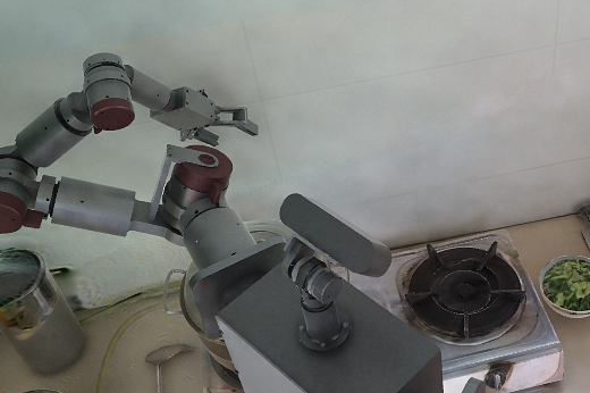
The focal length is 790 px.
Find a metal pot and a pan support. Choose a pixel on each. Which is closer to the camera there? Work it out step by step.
Metal pot: at (217, 345), depth ≈ 148.0 cm
Pan support: at (419, 277), depth ≈ 172.0 cm
Comparison: 148.0 < 172.0
Answer: metal pot
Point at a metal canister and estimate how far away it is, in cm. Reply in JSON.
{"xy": [33, 297], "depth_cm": 162.1}
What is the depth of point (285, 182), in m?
1.73
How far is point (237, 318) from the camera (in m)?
1.09
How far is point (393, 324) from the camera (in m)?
1.05
